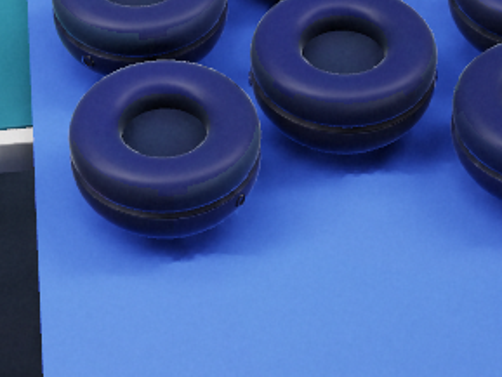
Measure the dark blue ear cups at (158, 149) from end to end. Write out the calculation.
Physical size ≈ 7.9 cm
Opposite edges: (69, 149), (260, 149)
Size in the image = 260 - 69 = 191 px
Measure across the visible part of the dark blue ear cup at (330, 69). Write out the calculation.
Physical size ≈ 7.9 cm
Opposite edges: (250, 69), (435, 69)
Size in the image = 435 - 250 = 185 px
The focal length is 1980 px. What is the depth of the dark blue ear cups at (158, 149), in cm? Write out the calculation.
Depth = focal length · physical size / size in the image = 1980 · 7.9 / 191 = 81.9 cm
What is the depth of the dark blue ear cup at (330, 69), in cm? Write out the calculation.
Depth = focal length · physical size / size in the image = 1980 · 7.9 / 185 = 84.6 cm
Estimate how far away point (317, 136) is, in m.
0.84
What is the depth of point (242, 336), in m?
0.79
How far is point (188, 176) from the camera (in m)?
0.80
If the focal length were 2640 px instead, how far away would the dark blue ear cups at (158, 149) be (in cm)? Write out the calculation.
Depth = focal length · physical size / size in the image = 2640 · 7.9 / 191 = 109.2 cm
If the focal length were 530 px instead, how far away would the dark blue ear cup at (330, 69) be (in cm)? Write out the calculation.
Depth = focal length · physical size / size in the image = 530 · 7.9 / 185 = 22.6 cm
